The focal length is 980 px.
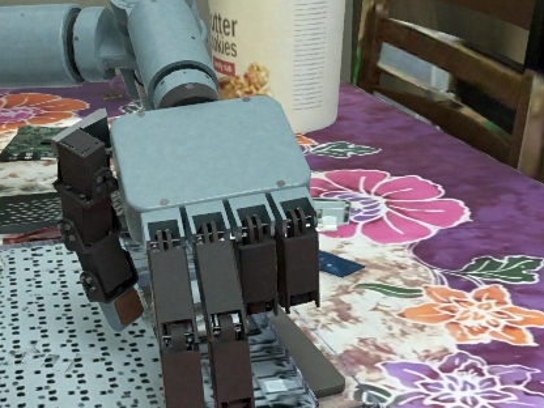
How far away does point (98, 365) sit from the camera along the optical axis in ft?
2.098

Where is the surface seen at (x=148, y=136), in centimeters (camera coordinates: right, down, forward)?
(-7.4, -4.0, 58.8)

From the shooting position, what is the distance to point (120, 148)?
22.79 inches

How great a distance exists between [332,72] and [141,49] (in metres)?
0.558

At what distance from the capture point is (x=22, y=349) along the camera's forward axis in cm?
65.8

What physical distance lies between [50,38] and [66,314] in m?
0.213

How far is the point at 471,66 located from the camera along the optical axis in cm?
122.3

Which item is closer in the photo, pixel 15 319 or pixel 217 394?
pixel 217 394

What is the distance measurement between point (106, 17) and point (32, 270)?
0.681ft

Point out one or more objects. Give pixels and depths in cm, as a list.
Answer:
- black laptop battery (32, 216): 91.7 cm

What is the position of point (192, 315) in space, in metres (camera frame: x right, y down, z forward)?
(-0.042, 0.059, 0.519)

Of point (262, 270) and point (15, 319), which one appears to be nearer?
point (262, 270)

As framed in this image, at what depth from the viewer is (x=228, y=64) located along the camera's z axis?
46.29 inches

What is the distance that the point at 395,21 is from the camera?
1379 millimetres

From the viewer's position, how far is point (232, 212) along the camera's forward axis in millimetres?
545

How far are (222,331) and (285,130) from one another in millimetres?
138

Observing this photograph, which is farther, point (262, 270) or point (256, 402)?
point (256, 402)

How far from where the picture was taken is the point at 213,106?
2.004 feet
